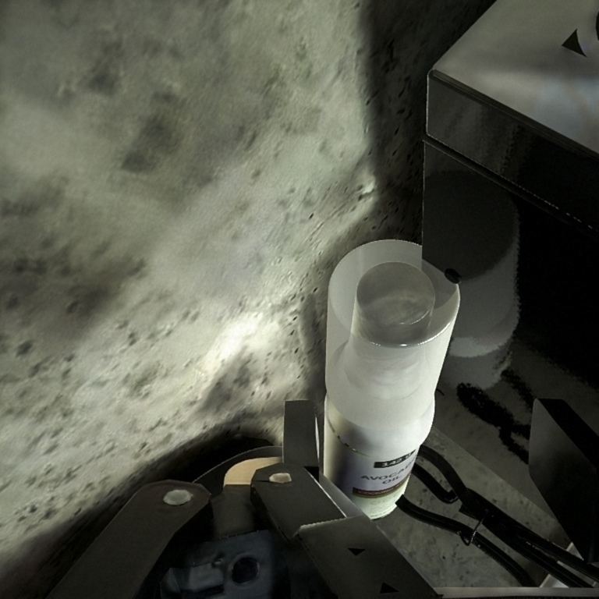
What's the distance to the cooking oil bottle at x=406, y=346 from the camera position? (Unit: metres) 0.237 metres
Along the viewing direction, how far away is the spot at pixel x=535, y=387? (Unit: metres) 0.272 metres
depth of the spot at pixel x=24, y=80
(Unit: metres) 0.114 metres
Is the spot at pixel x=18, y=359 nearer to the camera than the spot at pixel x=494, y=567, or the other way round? the spot at pixel x=18, y=359
